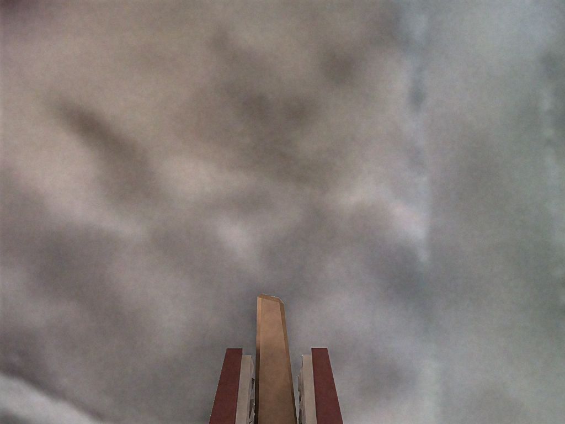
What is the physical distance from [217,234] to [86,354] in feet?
0.16

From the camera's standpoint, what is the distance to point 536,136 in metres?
0.18

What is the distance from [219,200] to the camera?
17.0 centimetres

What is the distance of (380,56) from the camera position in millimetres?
177

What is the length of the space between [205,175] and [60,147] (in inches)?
1.62

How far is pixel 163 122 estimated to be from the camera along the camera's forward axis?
0.17 meters

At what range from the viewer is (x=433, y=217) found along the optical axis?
0.565 ft

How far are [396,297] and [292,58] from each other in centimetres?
7.4

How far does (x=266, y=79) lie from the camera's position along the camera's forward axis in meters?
0.17

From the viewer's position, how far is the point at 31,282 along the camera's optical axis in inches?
6.55

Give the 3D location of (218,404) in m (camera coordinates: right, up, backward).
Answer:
(-0.012, -0.037, -0.117)

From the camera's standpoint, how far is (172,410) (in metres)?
0.16

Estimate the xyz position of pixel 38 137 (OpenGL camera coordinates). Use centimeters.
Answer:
(-6.8, 2.1, -17.1)

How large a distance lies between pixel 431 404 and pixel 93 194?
110 millimetres
